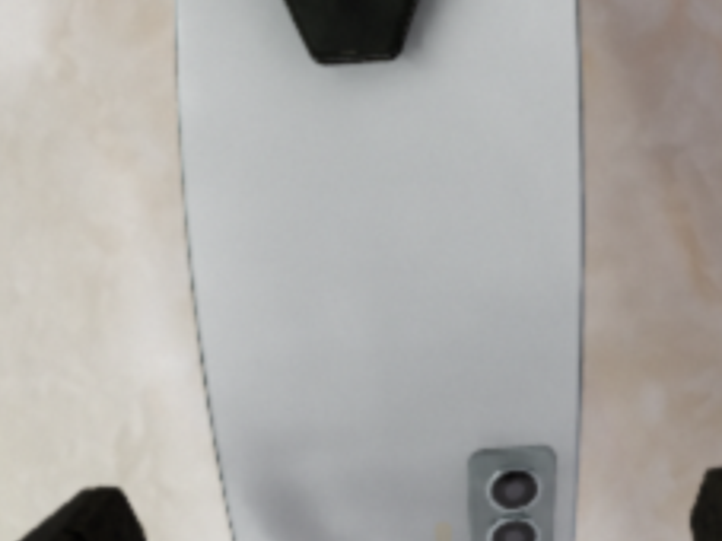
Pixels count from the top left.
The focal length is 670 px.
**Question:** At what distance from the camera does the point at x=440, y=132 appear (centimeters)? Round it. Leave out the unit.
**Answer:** 11

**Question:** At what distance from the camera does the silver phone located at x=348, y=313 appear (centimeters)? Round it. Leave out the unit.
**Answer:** 12

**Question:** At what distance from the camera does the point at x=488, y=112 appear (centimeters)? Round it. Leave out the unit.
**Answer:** 11

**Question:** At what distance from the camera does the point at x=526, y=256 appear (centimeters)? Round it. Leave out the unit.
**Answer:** 11

